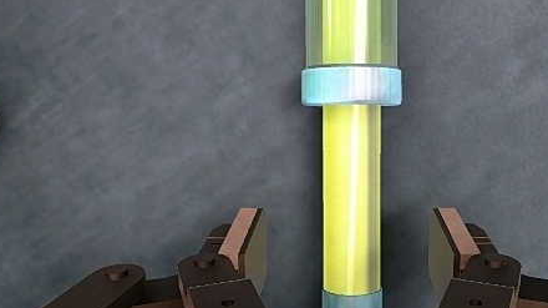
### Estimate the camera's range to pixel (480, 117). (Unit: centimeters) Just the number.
20.4

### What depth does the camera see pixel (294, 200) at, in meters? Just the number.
0.212

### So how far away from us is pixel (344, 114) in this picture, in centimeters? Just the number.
18.5

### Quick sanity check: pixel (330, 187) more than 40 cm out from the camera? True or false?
False.

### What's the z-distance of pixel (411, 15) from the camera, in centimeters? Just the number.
20.5

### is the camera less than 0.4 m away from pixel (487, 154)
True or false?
True.

